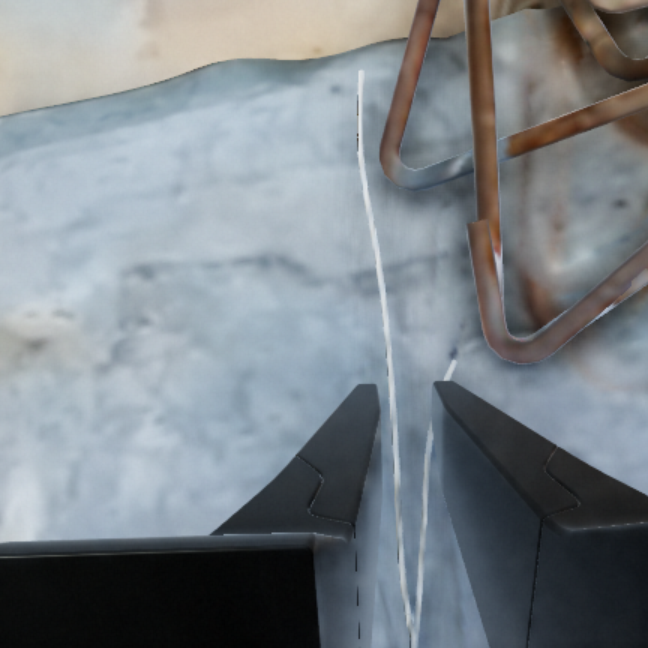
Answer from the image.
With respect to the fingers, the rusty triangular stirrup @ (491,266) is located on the right.
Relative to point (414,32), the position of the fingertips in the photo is lower.
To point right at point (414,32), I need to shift 5 millimeters right and 73 millimeters up.
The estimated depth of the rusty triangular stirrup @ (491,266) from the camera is 128 millimeters.
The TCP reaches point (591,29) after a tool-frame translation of 48 millimeters right, 74 millimeters up and 53 millimeters forward.
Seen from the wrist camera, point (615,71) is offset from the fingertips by 53 millimeters right.
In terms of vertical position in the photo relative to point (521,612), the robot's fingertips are further up.
